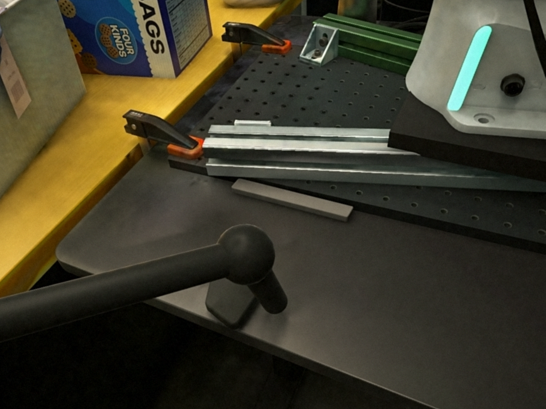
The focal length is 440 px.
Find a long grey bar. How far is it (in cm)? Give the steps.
Pixel: (252, 186)
Endpoints: (233, 185), (351, 214)
Size in pixels = sqrt((351 - 233)**2 + (214 - 185)**2) = 122 px
Actual size ~ 12.5 cm
Distance from the camera = focal length * actual size / size in pixels = 440 * 12.5 / 122 = 45.1 cm
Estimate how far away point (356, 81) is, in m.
0.58
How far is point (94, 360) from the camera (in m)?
1.16
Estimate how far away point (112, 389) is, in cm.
109.7
